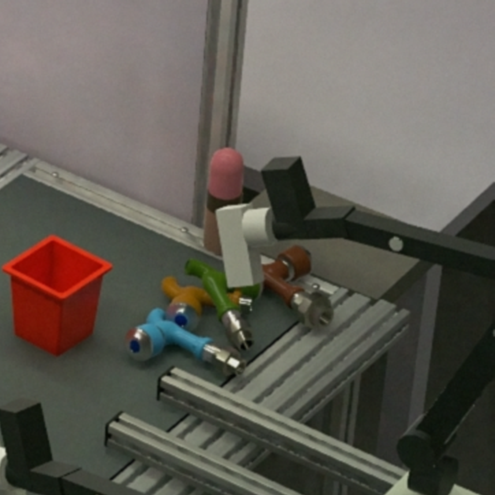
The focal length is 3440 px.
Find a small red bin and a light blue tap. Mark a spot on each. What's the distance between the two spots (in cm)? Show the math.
Small red bin: pixel (58, 302), depth: about 382.6 cm
Light blue tap: pixel (153, 337), depth: about 385.5 cm
Difference in the image plane: about 11.4 cm
Depth difference = 385.5 - 382.6 = 2.9 cm
Total distance = sqrt(difference in the image plane^2 + depth difference^2) = sqrt(11.4^2 + 2.9^2) = 11.8 cm
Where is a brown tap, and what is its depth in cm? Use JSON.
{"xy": [311, 312], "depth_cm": 392.8}
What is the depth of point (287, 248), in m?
4.076
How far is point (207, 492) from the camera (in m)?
3.679
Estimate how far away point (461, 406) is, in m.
3.487
